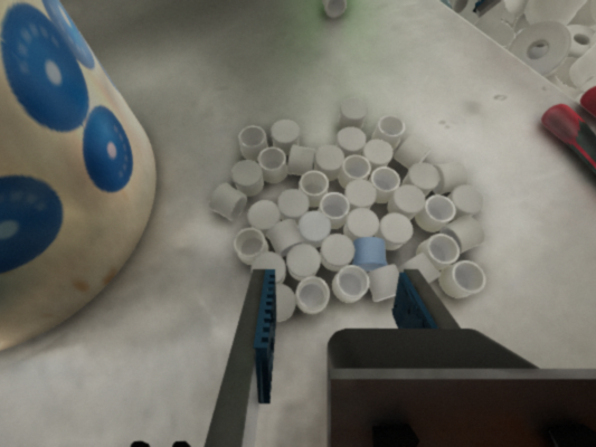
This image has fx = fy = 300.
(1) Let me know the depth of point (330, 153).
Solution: 20.8 centimetres
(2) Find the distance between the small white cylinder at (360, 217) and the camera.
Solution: 19.1 centimetres
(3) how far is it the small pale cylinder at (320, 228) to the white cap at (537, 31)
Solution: 36.4 centimetres
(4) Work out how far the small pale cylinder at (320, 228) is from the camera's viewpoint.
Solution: 18.8 centimetres
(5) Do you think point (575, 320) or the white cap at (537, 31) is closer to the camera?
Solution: point (575, 320)
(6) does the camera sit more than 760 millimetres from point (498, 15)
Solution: no
